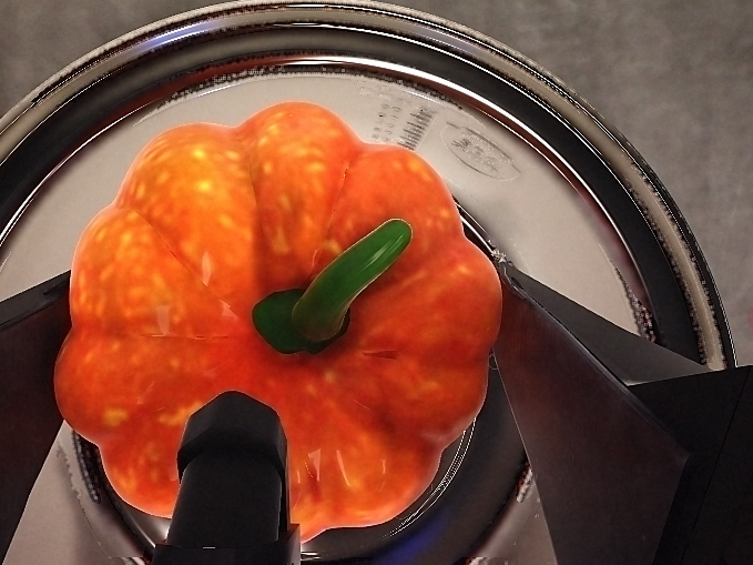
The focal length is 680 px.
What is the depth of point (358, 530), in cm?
26.2
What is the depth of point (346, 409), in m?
0.11
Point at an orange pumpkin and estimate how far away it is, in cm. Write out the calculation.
Location: (210, 254)
Edges: (71, 277), (488, 360)
Apparent size = √((488 − 71)² + (360 − 277)²) = 425 px
True size ≈ 7.0 cm
Depth = focal length × true size ÷ apparent size = 680 × 7.0 ÷ 425 = 11.2 cm
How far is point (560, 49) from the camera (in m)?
0.33
